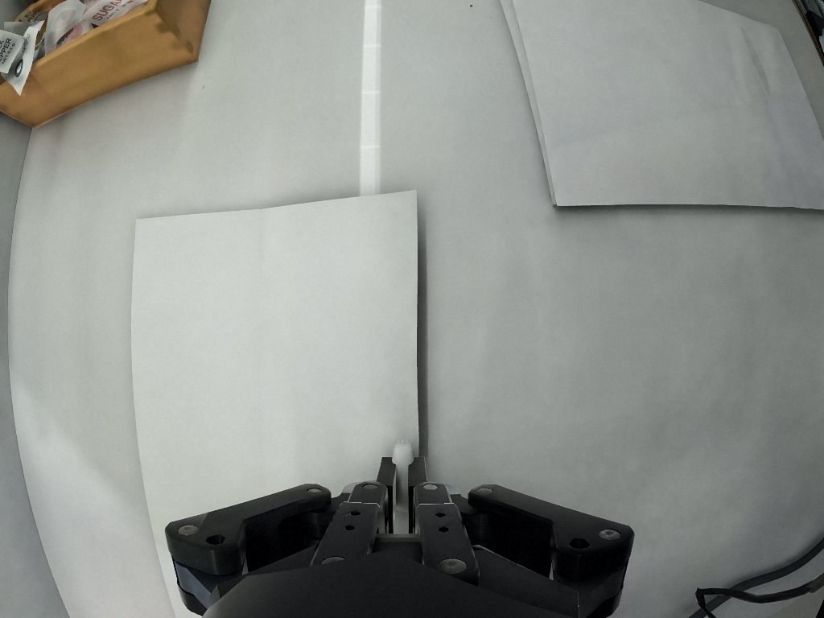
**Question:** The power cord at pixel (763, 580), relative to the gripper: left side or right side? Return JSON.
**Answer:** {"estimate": "right"}

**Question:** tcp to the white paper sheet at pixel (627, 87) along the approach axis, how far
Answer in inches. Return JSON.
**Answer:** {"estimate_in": 0.8}

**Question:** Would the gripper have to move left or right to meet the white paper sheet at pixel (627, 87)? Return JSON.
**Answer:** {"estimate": "right"}

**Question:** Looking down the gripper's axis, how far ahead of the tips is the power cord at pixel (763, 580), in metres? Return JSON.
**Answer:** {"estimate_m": 0.016}

